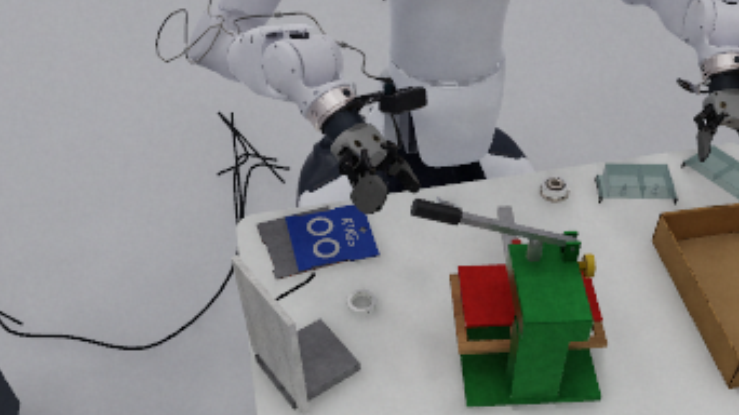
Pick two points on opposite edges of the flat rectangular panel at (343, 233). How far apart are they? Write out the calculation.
True size ≈ 14.2 cm
Opposite edges: (292, 244), (371, 228)
Size in pixels = sqrt((371 - 292)^2 + (244 - 228)^2) = 81 px
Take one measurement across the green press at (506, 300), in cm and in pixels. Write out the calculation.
True size ≈ 21.0 cm
Opposite edges: (453, 308), (593, 288)
Size in pixels = sqrt((593 - 453)^2 + (308 - 288)^2) = 141 px
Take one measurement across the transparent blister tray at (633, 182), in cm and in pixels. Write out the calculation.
True size ≈ 13.6 cm
Opposite edges: (596, 182), (674, 184)
Size in pixels = sqrt((674 - 596)^2 + (184 - 182)^2) = 78 px
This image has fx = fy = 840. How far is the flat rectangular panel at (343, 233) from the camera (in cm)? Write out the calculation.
Distance = focal length * true size / size in pixels = 840 * 14.2 / 81 = 147.3 cm
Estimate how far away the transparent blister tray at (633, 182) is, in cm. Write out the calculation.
Distance = focal length * true size / size in pixels = 840 * 13.6 / 78 = 146.5 cm
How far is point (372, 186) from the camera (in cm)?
113.5
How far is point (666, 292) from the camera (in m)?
1.385
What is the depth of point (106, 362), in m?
2.157
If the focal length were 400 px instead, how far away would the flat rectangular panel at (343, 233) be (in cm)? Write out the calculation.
Distance = focal length * true size / size in pixels = 400 * 14.2 / 81 = 70.1 cm
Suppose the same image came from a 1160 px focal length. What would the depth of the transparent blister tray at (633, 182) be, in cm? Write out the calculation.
Distance = focal length * true size / size in pixels = 1160 * 13.6 / 78 = 202.3 cm
